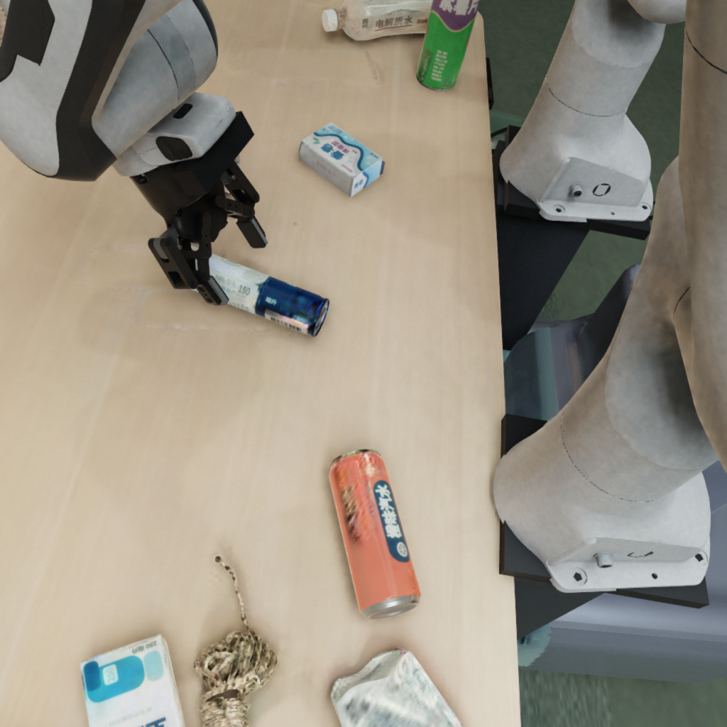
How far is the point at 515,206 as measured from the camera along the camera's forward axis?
89.8 centimetres

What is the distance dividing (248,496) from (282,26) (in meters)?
0.806

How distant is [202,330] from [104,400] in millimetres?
130

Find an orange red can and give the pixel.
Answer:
(380, 546)

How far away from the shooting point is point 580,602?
733 mm

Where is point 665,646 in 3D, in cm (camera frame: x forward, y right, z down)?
(98.3, 45.2, 42.4)

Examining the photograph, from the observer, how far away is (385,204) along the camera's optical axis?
0.886m

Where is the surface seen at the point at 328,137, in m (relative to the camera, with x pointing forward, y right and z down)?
(0.889, -0.048, -0.306)

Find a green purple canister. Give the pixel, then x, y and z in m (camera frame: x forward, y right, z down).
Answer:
(456, 35), at (0.959, 0.135, -0.479)

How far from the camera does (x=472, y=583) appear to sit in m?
0.627

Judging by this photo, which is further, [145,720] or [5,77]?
[145,720]

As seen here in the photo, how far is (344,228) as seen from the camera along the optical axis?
851mm

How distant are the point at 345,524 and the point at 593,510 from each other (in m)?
0.217

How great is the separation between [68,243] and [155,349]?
18.8cm

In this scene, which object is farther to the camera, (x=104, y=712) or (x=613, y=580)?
(x=613, y=580)

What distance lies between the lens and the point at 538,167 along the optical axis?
0.875 metres

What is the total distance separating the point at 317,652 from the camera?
22.69 inches

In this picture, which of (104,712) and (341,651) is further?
(341,651)

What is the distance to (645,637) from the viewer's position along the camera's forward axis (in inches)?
38.34
